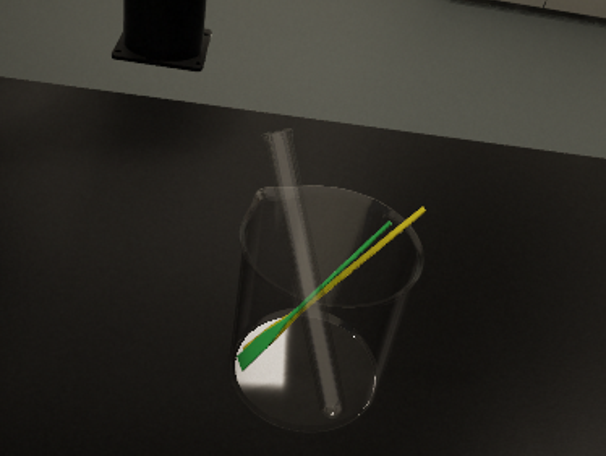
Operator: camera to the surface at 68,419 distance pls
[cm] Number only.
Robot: 33.9
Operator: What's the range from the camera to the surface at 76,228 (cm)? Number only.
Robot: 44.5
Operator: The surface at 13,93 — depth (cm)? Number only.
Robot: 55.7
